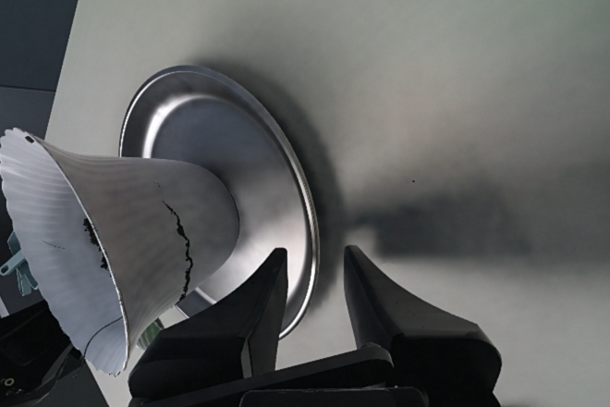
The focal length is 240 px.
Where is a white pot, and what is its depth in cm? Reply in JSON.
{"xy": [142, 265], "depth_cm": 10.4}
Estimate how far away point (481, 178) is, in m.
0.100
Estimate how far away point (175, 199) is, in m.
0.127
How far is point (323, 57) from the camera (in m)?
0.120
